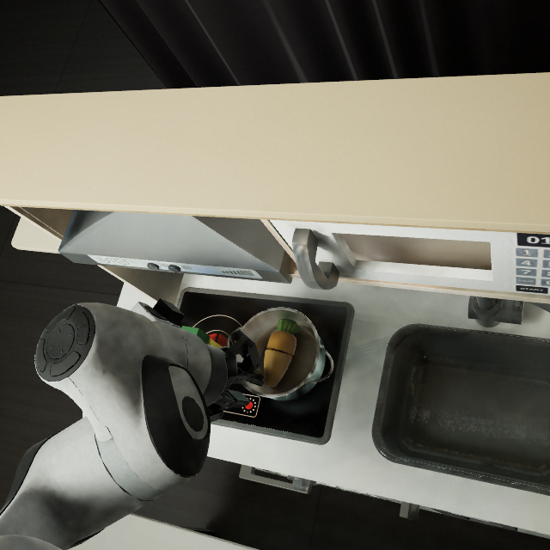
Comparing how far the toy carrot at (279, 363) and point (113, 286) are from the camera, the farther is point (113, 286).
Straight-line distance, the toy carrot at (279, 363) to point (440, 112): 0.45 m.
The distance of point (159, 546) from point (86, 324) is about 0.57 m.
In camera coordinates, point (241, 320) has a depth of 0.92 m.
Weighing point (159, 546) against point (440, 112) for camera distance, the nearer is point (440, 112).
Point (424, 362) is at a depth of 0.87 m.
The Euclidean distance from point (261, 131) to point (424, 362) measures 0.47 m.
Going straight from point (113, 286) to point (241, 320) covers 0.92 m.
